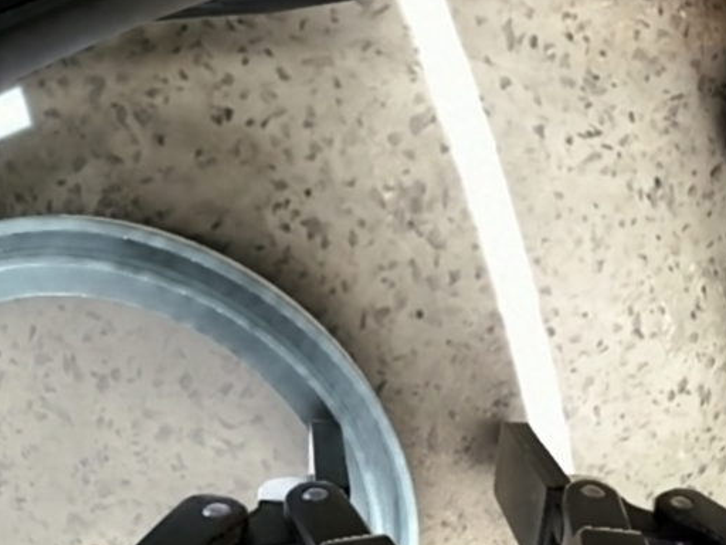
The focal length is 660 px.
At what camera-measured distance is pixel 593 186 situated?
0.164 m

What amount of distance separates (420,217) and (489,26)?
51mm

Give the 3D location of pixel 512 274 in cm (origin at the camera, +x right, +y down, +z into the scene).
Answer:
(3.8, 0.0, 16.6)

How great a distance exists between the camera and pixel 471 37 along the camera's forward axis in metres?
0.155

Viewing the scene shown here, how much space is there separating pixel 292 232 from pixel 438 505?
86mm

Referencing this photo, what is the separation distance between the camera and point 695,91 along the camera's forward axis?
16.2 cm

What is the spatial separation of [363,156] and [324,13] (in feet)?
0.119

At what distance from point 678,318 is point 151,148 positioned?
14.7 centimetres

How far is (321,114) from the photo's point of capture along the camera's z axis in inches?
6.11

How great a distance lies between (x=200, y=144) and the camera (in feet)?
0.504

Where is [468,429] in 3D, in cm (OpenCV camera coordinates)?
(2.9, 4.2, 17.3)

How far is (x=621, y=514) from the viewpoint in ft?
0.371

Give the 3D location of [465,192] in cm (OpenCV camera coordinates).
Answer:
(2.5, -2.0, 16.2)

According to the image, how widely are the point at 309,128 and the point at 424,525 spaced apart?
11.2 cm

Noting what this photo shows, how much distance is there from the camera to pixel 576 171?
0.163 m

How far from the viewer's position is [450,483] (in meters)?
0.176

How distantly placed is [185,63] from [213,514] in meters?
0.103

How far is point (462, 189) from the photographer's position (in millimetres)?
161
